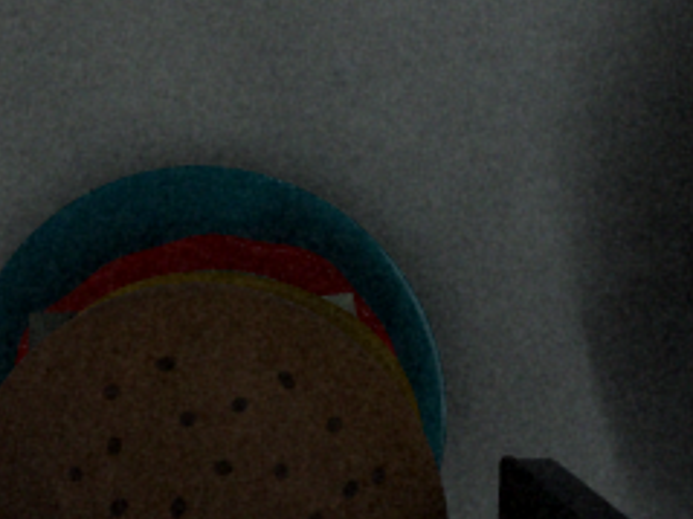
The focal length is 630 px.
The point at x=674, y=343 is at a depth of 157 mm.
In this image, the depth of the point at x=143, y=4 is roughly 128 mm.
Going straight from the point at x=674, y=343 to the point at x=126, y=245 covers 122 mm.
Relative to the camera, the point at x=137, y=129 sits at a depth of 130 mm.
In the comparison between the point at x=253, y=375 and the point at x=126, y=245, the closer to the camera is the point at x=253, y=375.
Comparing how far the point at x=427, y=21 and the point at x=7, y=355 are from the camera, the nearer is the point at x=7, y=355.
The vector from the point at x=143, y=4 to the point at x=427, y=21 has a length of 62 mm.
